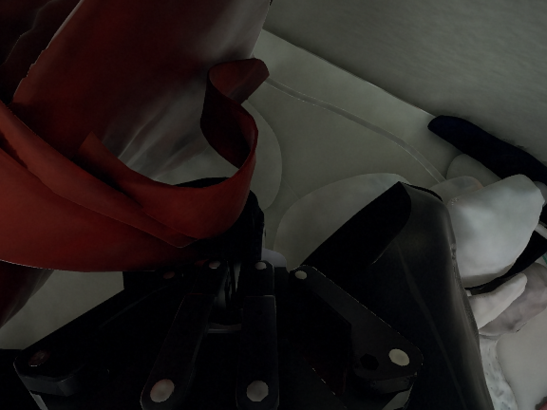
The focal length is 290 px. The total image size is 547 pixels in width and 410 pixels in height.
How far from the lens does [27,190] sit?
0.077 metres

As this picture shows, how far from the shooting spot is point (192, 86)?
0.157m

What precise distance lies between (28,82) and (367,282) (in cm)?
14.2

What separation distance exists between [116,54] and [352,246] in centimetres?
14.2

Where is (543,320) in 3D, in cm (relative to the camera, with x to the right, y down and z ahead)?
(32.0, 13.6, 34.0)

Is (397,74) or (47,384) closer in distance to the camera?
(47,384)

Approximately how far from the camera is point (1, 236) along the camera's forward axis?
0.267 ft

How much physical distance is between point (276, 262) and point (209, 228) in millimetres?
45

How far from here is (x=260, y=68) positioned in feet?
0.732

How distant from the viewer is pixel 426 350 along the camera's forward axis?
136 millimetres

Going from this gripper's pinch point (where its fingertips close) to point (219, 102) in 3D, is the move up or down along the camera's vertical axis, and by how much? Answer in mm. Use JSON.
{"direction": "up", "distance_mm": 65}

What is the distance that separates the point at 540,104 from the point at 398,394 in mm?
282

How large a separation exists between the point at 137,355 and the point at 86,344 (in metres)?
0.029

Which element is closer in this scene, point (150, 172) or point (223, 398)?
point (223, 398)

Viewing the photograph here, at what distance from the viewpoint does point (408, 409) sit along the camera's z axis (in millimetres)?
125

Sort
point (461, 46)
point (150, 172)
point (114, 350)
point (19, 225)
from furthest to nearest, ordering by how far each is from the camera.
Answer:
1. point (461, 46)
2. point (150, 172)
3. point (114, 350)
4. point (19, 225)

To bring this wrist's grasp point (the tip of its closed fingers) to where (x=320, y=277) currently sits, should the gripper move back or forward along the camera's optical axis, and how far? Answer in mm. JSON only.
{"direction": "back", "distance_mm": 53}

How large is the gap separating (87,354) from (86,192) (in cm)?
5.3

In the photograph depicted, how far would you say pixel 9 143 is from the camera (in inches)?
2.98

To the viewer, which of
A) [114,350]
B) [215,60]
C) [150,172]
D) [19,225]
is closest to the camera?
[19,225]

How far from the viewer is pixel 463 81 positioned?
264 millimetres

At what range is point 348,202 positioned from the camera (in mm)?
266

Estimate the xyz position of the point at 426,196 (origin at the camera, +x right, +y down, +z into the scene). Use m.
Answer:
(0.106, -0.006, 0.200)

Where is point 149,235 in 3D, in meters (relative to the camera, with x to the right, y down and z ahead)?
(-0.045, 0.011, 0.108)

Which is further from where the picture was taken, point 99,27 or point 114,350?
point 114,350

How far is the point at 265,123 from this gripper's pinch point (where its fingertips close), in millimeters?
162

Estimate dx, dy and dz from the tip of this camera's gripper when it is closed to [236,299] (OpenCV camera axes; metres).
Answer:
(-0.007, 0.039, 0.005)
